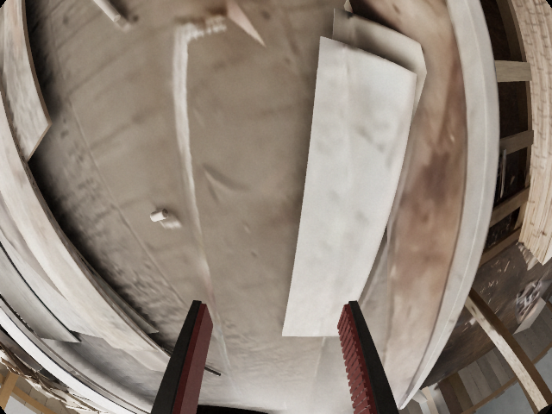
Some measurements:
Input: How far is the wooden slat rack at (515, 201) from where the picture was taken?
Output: approximately 34.1 inches
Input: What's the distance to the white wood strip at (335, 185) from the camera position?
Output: approximately 4.6 inches
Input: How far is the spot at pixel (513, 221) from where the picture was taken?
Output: approximately 39.8 inches
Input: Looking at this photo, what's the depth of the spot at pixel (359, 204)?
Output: approximately 4.7 inches
